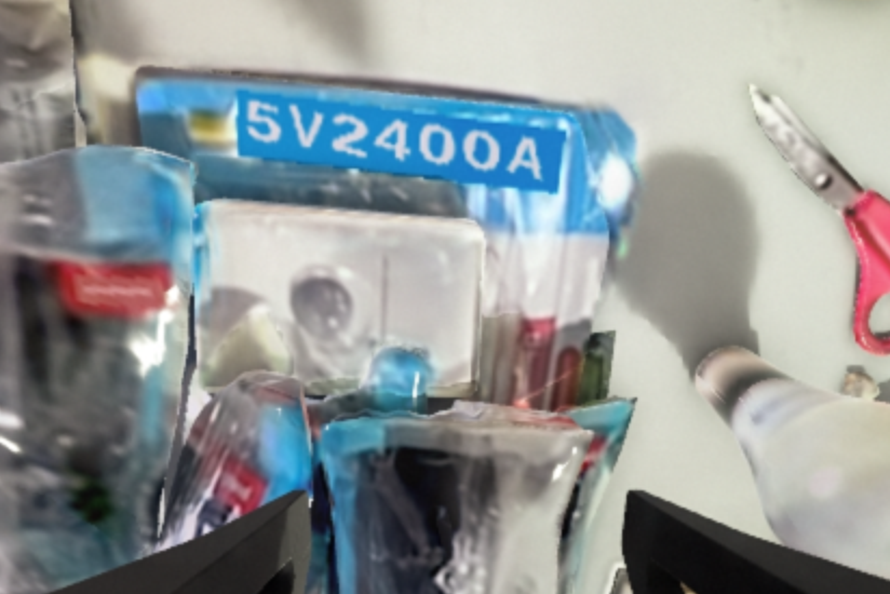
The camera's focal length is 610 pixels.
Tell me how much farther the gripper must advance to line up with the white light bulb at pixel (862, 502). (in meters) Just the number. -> 0.027
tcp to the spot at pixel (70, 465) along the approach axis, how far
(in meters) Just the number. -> 0.066
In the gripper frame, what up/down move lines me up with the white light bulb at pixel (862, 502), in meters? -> down by 0.015
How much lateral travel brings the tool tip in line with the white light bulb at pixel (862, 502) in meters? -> right by 0.102
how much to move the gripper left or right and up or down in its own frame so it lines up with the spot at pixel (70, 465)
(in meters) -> left by 0.124, then down by 0.027
